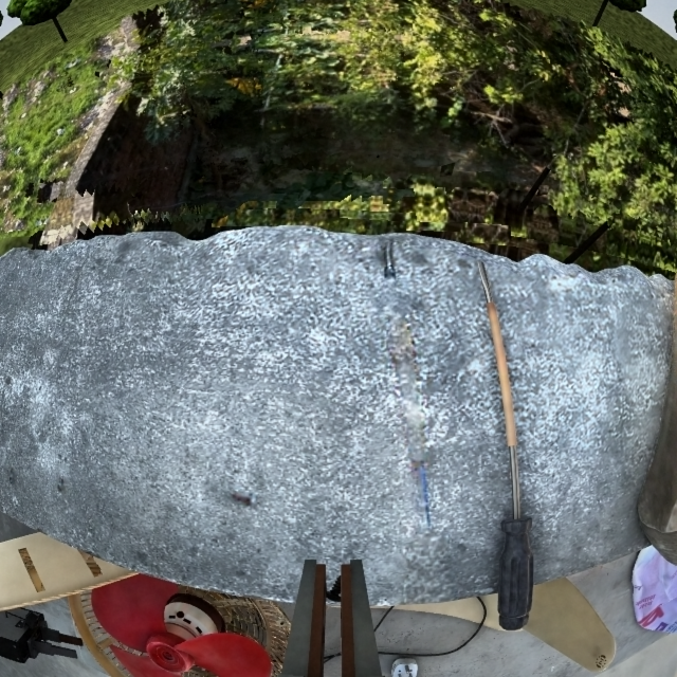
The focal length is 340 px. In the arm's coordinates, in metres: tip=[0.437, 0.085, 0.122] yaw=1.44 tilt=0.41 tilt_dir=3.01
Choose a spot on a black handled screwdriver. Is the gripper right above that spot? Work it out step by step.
Black handled screwdriver: at (510, 562)
Where the gripper would land: (335, 524)
Offset right in the image ~ 0.100 m
Offset up in the image ~ -0.029 m
Image right, in the arm's axes = (cos(yaw), sin(yaw)) = (cos(1.44), sin(1.44)) = (0.130, 0.991)
Image up, in the arm's axes = (-sin(yaw), cos(yaw)) = (-0.991, 0.130)
Move = offset right * image right + offset up * image up = 0.100 * (0.130, 0.991) + (-0.029) * (-0.991, 0.130) = (0.042, 0.095) m
Target = tip + move = (0.437, 0.085) + (0.042, 0.095) = (0.479, 0.180) m
Distance to move = sqrt(0.042**2 + 0.095**2) = 0.104 m
Lined up (within 0.02 m)? 0.104 >= 0.02, so no
